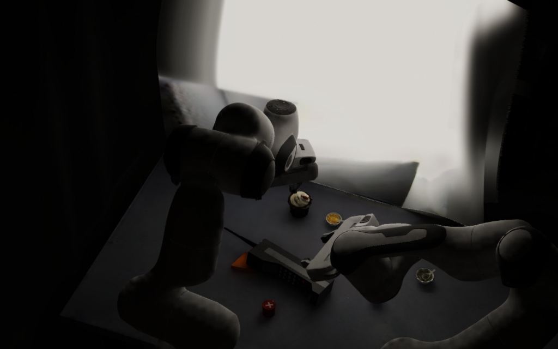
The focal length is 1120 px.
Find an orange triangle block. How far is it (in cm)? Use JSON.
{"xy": [238, 266], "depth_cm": 272.1}
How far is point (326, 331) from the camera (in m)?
2.620
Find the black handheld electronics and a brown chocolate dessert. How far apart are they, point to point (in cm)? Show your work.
Black handheld electronics: at (278, 260), depth ≈ 269.0 cm
Brown chocolate dessert: at (304, 202), depth ≈ 280.6 cm
Difference in the image plane ≈ 15.2 cm
Depth difference = 280.6 − 269.0 = 11.6 cm
Distance = √(difference in the image plane² + depth difference²) = √(15.2² + 11.6²) = 19.1 cm
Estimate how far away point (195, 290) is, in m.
2.685
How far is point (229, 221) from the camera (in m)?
2.833
